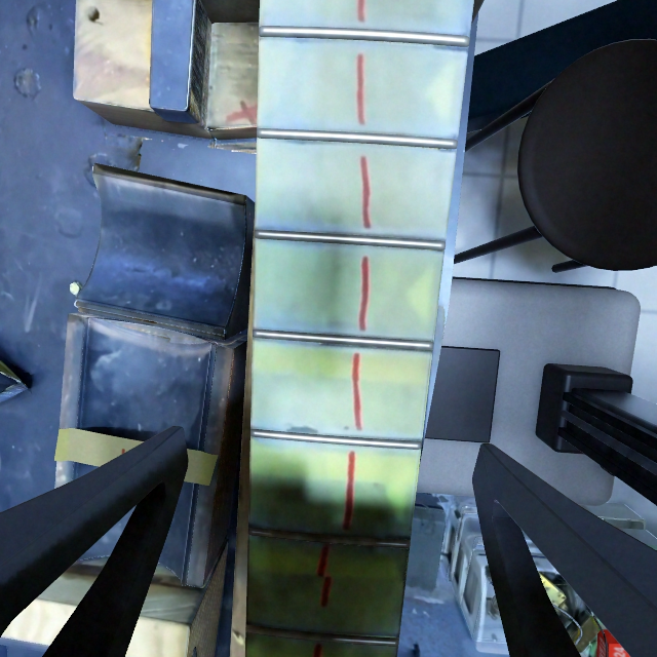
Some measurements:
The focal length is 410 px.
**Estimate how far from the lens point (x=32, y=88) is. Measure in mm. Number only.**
195

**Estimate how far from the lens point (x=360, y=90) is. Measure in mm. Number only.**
97

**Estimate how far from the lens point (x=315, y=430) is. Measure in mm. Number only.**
110

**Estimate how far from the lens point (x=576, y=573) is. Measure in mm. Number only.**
68

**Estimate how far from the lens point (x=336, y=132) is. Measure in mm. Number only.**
98

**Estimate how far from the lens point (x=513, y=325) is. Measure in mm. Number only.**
832

